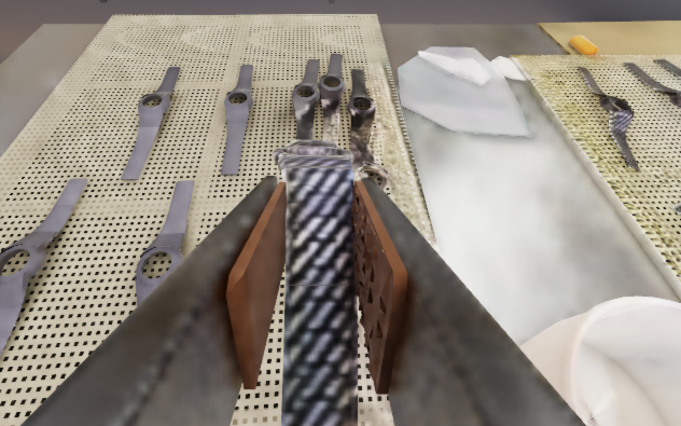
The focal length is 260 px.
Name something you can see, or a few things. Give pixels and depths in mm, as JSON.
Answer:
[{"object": "translucent plastic sheet", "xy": [484, 107], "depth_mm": 384}, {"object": "dark watch strap", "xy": [359, 135], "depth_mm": 324}, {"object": "cardboard sheet", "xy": [651, 33], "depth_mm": 522}]

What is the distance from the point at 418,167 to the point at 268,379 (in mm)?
262

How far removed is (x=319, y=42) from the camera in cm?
43.3

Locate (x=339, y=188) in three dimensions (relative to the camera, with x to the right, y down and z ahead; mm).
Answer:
(-1, -8, 86)

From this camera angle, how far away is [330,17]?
1.568 ft

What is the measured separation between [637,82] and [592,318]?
0.471 metres

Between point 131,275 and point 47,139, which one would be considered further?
point 47,139

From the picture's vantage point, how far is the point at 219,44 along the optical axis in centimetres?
42.4

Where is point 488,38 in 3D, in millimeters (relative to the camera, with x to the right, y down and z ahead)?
(263, -318, 488)

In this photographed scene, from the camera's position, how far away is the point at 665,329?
0.635 ft

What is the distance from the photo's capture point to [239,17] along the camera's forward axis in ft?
1.507

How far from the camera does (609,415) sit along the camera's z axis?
21.3cm

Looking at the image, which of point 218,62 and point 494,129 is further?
point 218,62

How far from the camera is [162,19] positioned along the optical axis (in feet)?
1.443

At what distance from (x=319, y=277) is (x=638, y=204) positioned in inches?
15.70

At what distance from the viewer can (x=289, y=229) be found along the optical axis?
77mm

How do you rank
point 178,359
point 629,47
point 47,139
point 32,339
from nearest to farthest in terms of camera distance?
point 178,359
point 32,339
point 47,139
point 629,47

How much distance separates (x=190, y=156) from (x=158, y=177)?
4.1 centimetres
